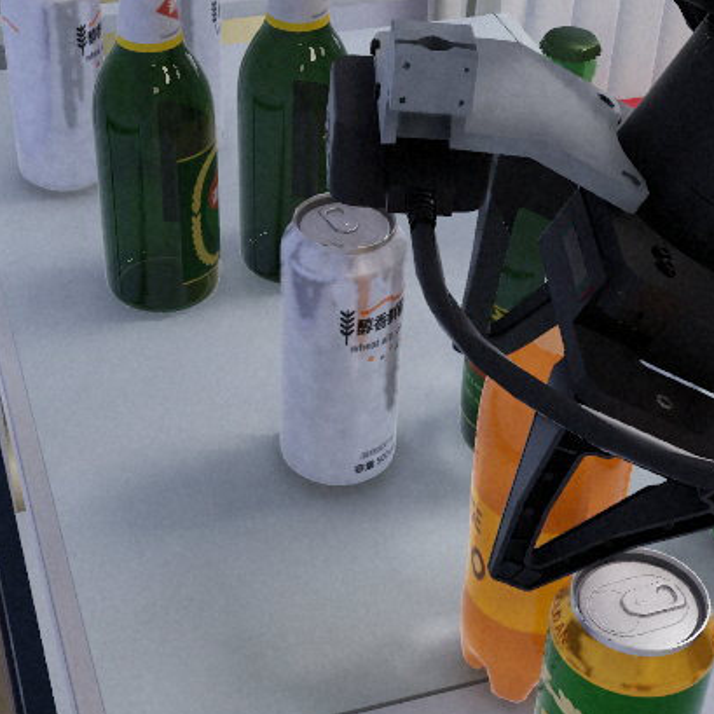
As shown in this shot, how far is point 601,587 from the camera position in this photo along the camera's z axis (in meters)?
0.607

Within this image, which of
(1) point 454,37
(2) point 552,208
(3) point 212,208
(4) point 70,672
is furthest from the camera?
(3) point 212,208

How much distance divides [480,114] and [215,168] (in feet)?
1.965

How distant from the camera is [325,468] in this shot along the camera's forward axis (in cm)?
86.3

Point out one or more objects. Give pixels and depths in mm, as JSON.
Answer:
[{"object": "white can", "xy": [63, 27], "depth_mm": 1027}, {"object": "green beer bottle", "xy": [170, 231], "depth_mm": 961}]

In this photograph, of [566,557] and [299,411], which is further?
[299,411]

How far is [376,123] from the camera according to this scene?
389 mm

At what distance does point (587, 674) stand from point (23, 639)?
210 mm

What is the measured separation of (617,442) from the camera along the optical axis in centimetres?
29.4

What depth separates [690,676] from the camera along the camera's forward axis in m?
0.585

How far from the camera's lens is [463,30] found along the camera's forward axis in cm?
36.5

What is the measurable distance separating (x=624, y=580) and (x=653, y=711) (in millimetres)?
52

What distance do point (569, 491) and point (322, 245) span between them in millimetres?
198

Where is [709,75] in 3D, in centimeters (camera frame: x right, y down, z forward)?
(8.7, -6.9, 38.0)

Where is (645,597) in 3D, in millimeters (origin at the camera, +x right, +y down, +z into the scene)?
(112, 94, 601)

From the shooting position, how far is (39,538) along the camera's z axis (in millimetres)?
844

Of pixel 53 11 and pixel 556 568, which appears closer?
pixel 556 568

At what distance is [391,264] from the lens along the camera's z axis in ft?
2.595
